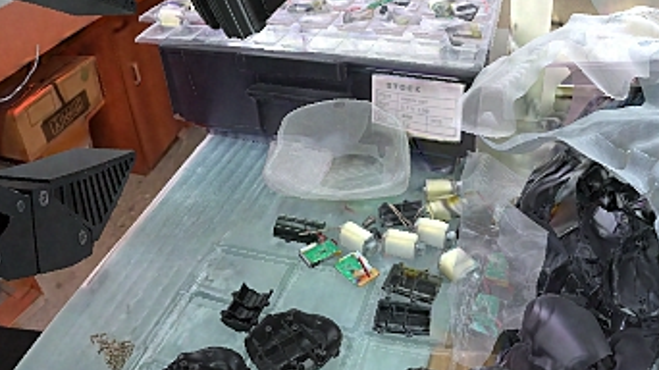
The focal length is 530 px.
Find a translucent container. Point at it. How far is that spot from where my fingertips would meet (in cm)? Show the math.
Where the fingertips would meet: pixel (107, 82), depth: about 20.1 cm
Translucent container: pixel (347, 149), depth: about 47.2 cm
Forward = object depth - fingertip depth = 47.2 - 20.1 = 27.1 cm
Right of the fingertips: about 11.3 cm
Down from the fingertips: about 4.8 cm
Total distance = sqrt(forward^2 + right^2 + down^2) = sqrt(27.1^2 + 11.3^2 + 4.8^2) = 29.8 cm
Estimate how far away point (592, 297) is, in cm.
28.1
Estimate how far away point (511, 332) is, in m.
0.311
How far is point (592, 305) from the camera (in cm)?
28.3
